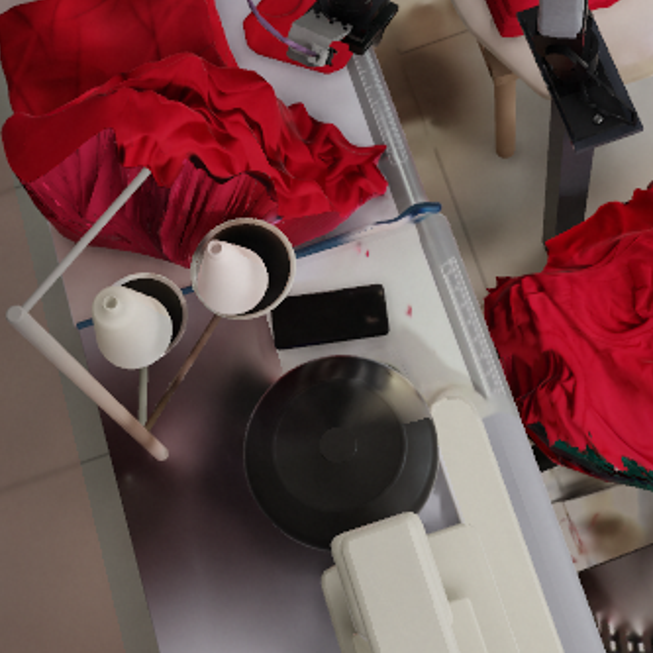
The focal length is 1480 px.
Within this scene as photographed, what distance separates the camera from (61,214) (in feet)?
6.141

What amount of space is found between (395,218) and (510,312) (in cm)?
26.4

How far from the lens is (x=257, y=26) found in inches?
82.14

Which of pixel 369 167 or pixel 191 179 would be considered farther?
pixel 369 167

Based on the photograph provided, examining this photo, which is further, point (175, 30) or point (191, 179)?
point (175, 30)

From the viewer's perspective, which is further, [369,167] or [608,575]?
[608,575]

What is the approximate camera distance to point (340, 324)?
6.351 feet

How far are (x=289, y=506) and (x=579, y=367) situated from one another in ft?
1.585

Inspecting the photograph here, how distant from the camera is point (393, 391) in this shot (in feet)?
6.077

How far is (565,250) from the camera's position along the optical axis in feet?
7.398

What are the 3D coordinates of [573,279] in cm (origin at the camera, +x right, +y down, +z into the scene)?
(36.1, -6.9, 215.8)

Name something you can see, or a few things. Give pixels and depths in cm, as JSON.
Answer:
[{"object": "black phone", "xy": [361, 304], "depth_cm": 194.0}, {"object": "round black disc", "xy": [355, 440], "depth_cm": 183.2}]

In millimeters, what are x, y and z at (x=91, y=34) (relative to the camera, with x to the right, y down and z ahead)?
(-327, -405, 2033)

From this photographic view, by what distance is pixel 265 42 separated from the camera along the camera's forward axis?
207.8 centimetres

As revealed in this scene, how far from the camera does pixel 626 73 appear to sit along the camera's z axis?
230.7cm

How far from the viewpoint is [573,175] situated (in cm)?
229.3

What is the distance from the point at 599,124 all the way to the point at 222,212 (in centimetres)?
52.1

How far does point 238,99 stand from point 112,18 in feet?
0.928
